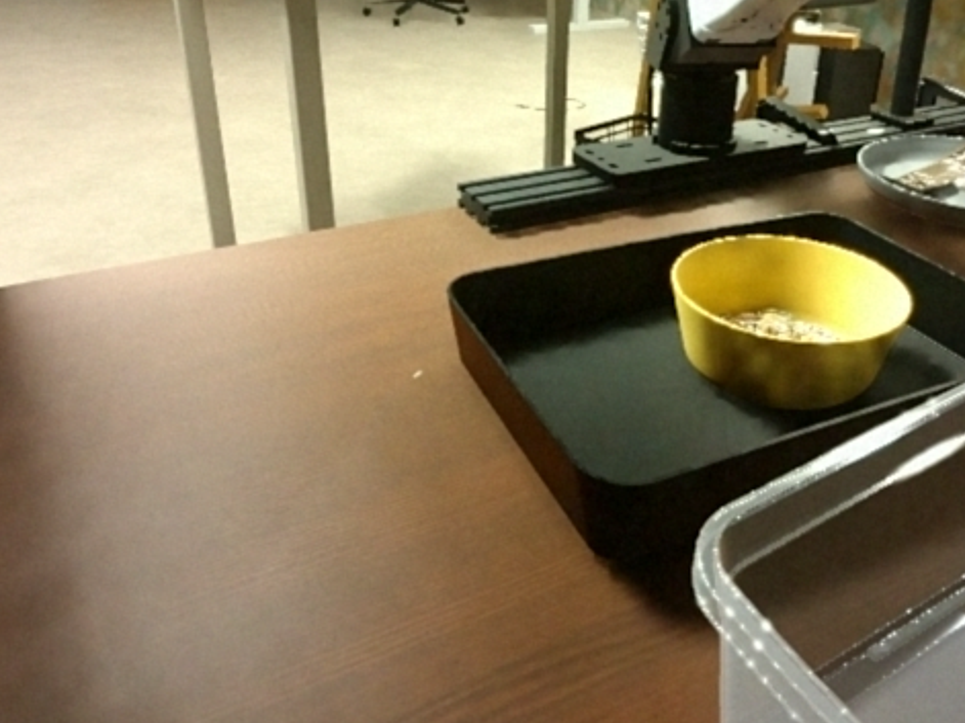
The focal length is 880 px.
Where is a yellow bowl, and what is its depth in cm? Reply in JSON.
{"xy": [748, 355], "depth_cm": 40.9}
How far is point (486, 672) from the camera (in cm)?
29.2
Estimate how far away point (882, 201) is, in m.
0.709
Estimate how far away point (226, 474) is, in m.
0.376
